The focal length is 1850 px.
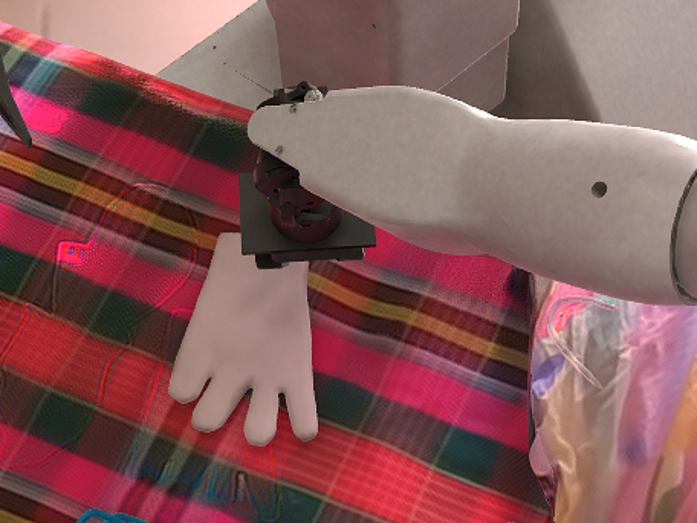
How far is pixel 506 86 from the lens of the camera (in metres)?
1.827

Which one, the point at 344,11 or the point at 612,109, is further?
the point at 612,109

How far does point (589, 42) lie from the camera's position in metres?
1.758

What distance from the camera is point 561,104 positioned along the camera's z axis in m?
1.783

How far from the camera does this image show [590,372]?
1335 mm

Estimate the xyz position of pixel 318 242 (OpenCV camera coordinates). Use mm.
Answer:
(-23, -14, 1401)

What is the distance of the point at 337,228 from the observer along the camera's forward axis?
1.404 meters

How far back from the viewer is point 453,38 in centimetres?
161.2

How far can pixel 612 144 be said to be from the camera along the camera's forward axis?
111.4cm

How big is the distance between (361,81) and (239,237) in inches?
8.21

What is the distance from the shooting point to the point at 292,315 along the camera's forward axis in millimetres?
1497

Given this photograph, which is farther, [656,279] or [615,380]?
[615,380]

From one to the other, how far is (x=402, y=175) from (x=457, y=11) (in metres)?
0.428

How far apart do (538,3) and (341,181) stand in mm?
603

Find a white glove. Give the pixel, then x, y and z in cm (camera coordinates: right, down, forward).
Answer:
(233, 346), at (-9.2, 6.8, 148.2)

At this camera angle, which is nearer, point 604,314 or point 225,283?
point 604,314

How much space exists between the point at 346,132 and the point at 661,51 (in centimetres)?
65.0

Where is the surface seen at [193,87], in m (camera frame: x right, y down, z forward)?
(-0.165, -0.184, 1.969)
